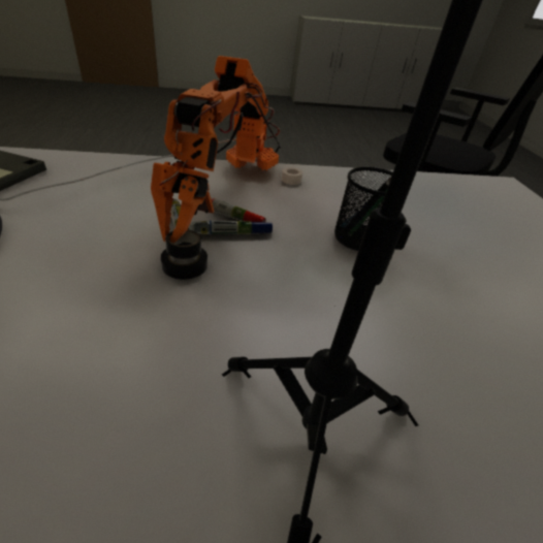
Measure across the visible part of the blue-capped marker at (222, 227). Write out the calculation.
True size ≈ 9.7 cm
Edges: (190, 227), (251, 227)
Size in the image = 251 − 190 = 61 px
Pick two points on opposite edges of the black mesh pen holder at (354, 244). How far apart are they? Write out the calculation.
True size ≈ 13.0 cm
Edges: (345, 246), (372, 167)
Size in the image = √((372 − 345)² + (246 − 167)²) = 83 px
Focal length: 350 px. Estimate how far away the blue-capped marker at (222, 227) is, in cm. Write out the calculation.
Distance = focal length × true size / size in the image = 350 × 9.7 / 61 = 55.7 cm
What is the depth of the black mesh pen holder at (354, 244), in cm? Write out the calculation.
Distance = focal length × true size / size in the image = 350 × 13.0 / 83 = 54.8 cm
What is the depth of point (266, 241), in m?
0.565
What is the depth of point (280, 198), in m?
0.679
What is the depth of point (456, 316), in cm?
46.1
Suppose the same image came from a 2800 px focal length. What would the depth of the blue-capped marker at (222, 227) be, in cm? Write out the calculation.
Distance = focal length × true size / size in the image = 2800 × 9.7 / 61 = 445.2 cm
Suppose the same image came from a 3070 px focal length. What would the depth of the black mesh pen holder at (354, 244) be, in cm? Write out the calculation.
Distance = focal length × true size / size in the image = 3070 × 13.0 / 83 = 480.8 cm
